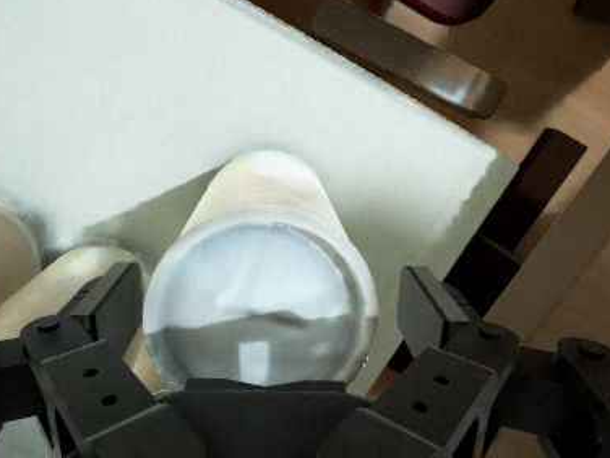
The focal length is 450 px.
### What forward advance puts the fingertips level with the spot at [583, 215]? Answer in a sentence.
For the fingertips to be even with the spot at [583, 215], the arm must advance 4.1 cm.

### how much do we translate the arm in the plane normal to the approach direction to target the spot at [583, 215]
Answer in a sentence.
Centering the claw on the spot at [583, 215] means moving it 12.9 cm to the right and 1.3 cm up.

